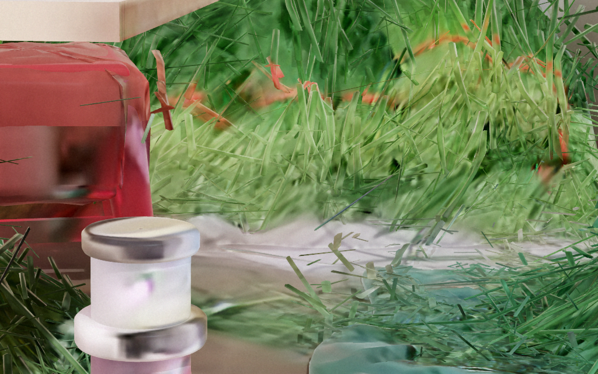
Tell me the distance from the viewpoint to point (425, 187). Answer in metres. Number only. 1.74
Need depth of point (399, 179) from the camera. Answer in metres. Number only. 1.71
How far is point (282, 168) from me, looking through this camera in metres? Number only. 1.75
From the camera, how far is point (538, 127) in metres? Number only. 1.75
Give the depth of point (200, 167) relative to the camera. Answer in metres. Number only. 1.74
Say the depth of point (360, 89). Answer in metres. Number only. 1.82
What is the depth value of point (590, 295) in metres? Number only. 1.30
